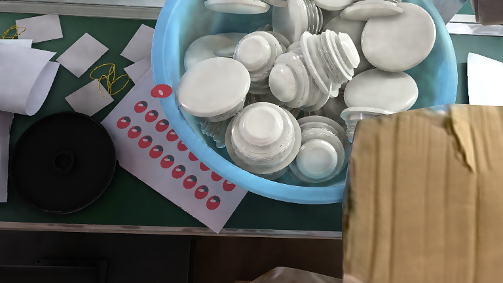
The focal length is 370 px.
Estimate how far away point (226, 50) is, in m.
0.490
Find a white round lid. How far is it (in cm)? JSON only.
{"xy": [211, 89], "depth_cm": 40.0}
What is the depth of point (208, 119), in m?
0.415
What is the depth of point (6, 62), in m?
0.510
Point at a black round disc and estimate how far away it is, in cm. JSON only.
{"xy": [69, 144], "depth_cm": 50.5}
